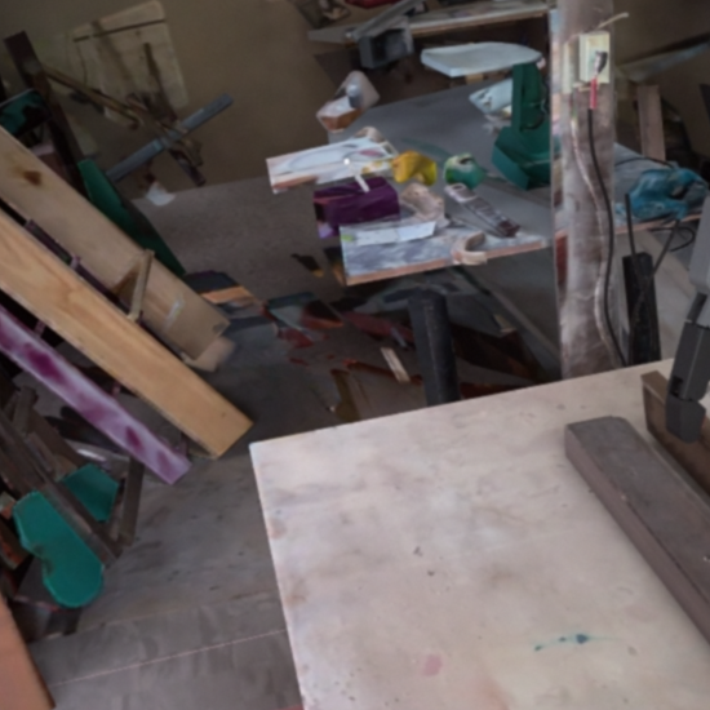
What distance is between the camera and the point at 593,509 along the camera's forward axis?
4.277 ft

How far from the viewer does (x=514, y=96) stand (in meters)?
2.48

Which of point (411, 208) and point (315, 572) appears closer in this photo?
point (315, 572)

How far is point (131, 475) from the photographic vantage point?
274.7 centimetres

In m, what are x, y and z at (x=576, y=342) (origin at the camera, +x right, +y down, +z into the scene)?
(0.473, -0.026, 2.155)

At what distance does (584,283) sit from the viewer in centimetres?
208.8

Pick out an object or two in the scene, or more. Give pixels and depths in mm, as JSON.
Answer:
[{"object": "grey-brown plank", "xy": [629, 476], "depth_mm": 1271}]

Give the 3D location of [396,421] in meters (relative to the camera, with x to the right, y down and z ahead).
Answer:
(0.065, 0.104, 1.570)

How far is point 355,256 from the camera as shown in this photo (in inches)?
87.07

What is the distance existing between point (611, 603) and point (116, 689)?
139.9cm

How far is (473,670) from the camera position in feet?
3.51

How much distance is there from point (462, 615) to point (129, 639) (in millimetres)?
1367

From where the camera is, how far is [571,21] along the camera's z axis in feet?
6.17

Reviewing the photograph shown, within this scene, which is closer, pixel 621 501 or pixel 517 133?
pixel 621 501

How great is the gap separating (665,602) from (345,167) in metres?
1.74

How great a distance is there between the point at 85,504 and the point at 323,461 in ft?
4.17

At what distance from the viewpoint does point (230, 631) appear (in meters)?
2.29
